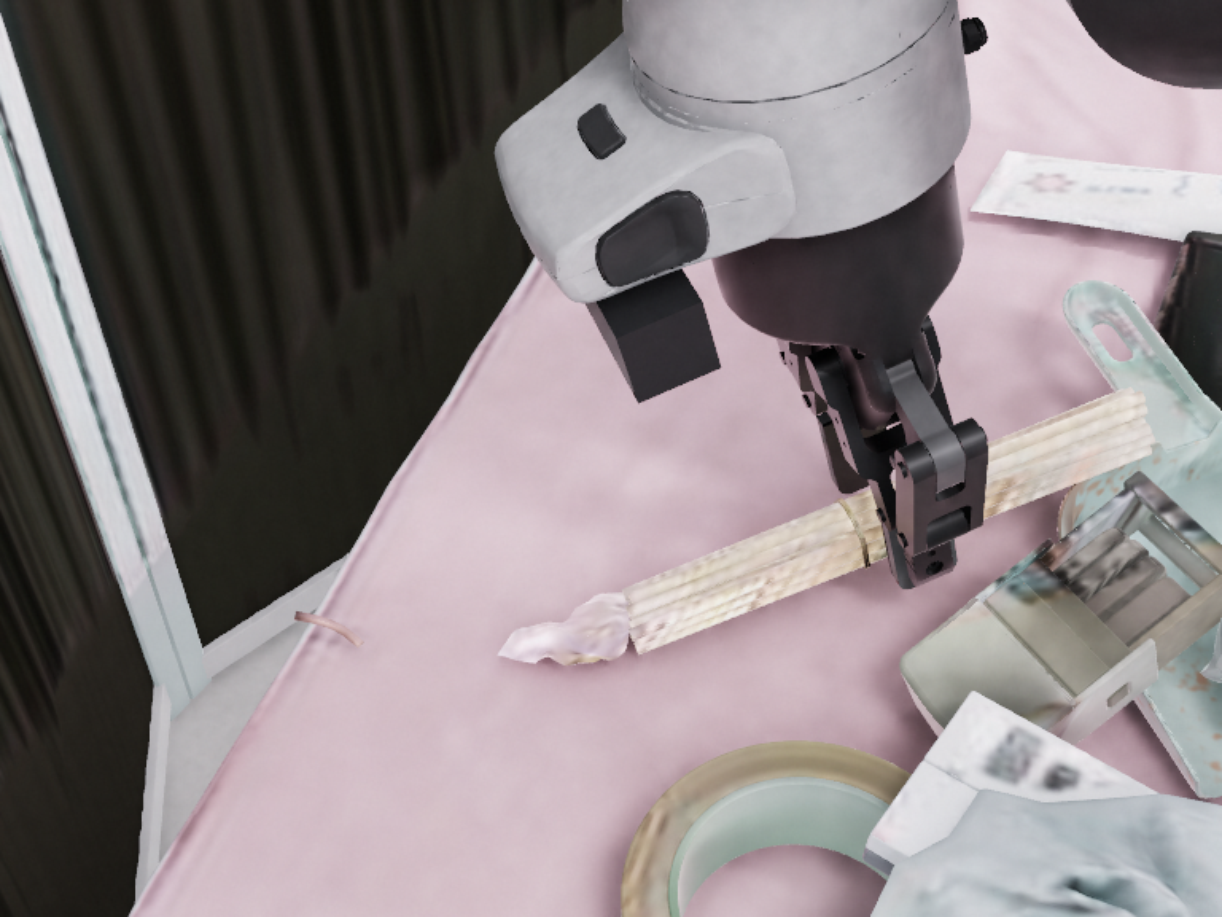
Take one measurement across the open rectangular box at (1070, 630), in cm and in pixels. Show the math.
Real span ~ 5.7 cm
Opposite edges: (1017, 563), (1128, 701)
Apparent span = sqrt((1128 - 1017)**2 + (701 - 563)**2) = 177 px
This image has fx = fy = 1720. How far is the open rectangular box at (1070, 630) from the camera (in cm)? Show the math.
Depth = focal length * real span / apparent span = 1720 * 5.7 / 177 = 55.4 cm
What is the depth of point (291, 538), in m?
1.49
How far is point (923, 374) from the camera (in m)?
0.51
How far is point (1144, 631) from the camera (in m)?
0.54
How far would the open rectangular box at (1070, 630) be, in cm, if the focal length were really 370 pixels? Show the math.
Depth = focal length * real span / apparent span = 370 * 5.7 / 177 = 11.9 cm
